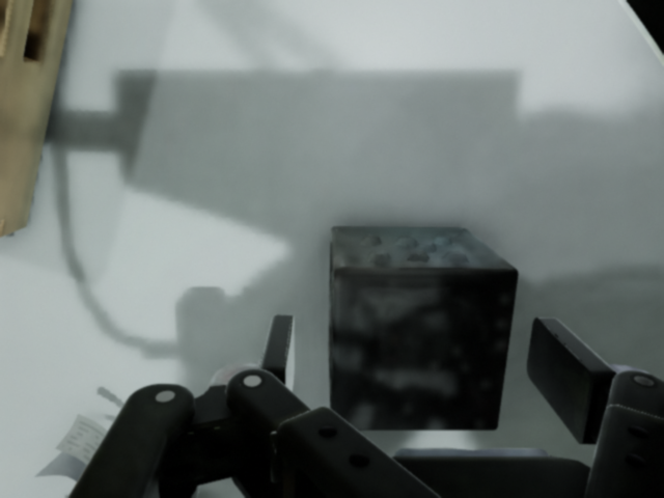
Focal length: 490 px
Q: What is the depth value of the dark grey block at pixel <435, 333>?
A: 147 mm
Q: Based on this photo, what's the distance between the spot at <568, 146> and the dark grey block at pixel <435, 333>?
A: 96 mm
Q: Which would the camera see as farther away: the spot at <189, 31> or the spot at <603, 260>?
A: the spot at <603, 260>
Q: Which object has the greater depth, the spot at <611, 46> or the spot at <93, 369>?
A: the spot at <93, 369>
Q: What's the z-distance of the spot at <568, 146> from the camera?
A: 186 mm
